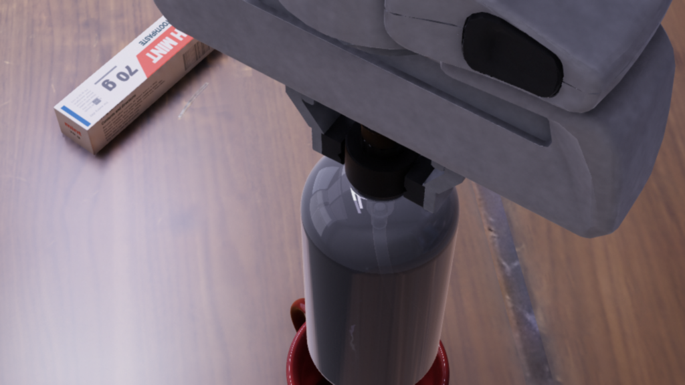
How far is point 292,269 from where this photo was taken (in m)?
0.74

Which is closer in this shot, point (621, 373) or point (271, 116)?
point (621, 373)

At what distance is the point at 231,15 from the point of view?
1.337 ft

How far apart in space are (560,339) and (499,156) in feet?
1.19

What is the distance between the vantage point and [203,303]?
28.41 inches

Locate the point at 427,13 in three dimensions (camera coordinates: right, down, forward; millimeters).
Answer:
(24, -51, 313)

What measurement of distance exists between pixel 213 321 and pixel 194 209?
89 millimetres

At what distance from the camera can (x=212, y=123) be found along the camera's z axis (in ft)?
2.65

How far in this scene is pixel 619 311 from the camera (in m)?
0.72

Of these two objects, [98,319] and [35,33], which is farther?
[35,33]

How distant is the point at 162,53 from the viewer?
807 mm

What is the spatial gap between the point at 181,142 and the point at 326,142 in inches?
14.34

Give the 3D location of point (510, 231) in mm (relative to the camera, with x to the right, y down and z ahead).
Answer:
(115, 27, 757)

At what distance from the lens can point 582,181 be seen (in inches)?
13.96

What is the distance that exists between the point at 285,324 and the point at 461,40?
42.2 centimetres

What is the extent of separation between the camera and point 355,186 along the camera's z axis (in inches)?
17.68

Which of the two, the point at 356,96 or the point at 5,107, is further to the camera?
the point at 5,107
